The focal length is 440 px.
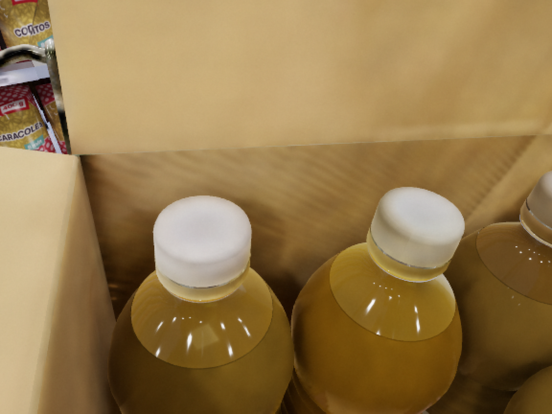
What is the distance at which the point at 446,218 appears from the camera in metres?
0.155

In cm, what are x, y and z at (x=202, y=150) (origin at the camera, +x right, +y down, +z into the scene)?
(-2.8, -2.1, 16.7)

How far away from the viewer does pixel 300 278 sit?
9.13 inches

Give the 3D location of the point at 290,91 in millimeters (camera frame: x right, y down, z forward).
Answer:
(6, -44, 166)

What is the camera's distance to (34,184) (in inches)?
5.35

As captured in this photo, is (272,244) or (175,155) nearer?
(175,155)

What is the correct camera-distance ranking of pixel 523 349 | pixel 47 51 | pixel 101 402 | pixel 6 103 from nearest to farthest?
1. pixel 101 402
2. pixel 523 349
3. pixel 47 51
4. pixel 6 103

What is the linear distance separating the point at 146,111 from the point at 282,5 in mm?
61

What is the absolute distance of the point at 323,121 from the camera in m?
0.174

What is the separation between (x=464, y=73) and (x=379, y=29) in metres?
0.044

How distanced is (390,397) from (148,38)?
15.8cm

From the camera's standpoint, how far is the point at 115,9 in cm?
14.0

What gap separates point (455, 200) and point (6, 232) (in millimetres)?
194

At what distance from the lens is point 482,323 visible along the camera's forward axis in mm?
196

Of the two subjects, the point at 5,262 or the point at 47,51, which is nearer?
the point at 5,262

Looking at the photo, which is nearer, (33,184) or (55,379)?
(55,379)

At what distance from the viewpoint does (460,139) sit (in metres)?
0.195

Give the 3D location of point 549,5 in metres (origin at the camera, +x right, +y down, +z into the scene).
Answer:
(0.113, -0.083, 0.179)

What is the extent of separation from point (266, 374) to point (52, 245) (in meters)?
0.086

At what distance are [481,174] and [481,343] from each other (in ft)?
0.262

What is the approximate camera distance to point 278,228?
20.4 centimetres

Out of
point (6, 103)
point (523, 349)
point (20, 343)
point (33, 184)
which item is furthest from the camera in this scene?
point (6, 103)

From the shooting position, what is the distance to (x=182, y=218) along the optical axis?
142mm
